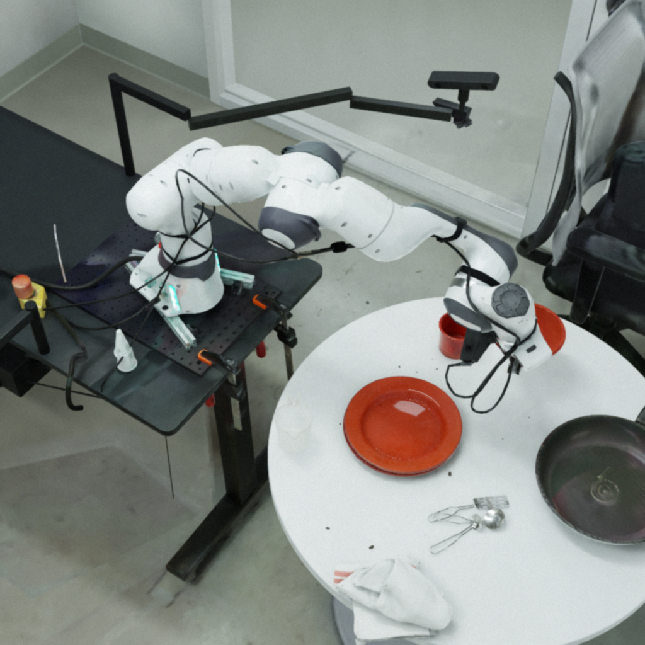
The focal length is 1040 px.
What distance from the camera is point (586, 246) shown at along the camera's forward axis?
2.720 metres

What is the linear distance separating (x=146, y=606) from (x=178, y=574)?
0.425 ft

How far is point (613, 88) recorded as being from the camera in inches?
106.56

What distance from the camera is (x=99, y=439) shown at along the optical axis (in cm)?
316.7

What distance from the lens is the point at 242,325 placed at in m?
2.394

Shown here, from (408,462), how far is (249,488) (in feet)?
2.713

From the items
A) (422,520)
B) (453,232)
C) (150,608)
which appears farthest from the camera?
(150,608)

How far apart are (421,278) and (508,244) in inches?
62.47

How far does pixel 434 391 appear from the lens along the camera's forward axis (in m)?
2.342

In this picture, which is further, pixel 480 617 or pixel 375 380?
pixel 375 380

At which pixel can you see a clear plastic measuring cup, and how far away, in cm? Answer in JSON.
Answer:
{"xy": [291, 426], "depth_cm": 230.7}

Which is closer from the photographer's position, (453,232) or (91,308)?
(453,232)

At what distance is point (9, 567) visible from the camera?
2.885 meters

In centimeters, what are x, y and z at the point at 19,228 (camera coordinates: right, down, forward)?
(-76.2, -23.7, 261.1)

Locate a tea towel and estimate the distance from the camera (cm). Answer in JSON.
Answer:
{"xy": [407, 584], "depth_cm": 195.1}

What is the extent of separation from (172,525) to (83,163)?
1.046 metres

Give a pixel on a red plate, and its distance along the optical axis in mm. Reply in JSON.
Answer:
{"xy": [414, 434], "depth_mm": 2284}

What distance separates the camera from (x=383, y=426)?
2.298m

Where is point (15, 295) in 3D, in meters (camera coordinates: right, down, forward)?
(-0.727, -0.063, 2.463)

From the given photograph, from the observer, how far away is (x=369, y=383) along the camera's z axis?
2.395m
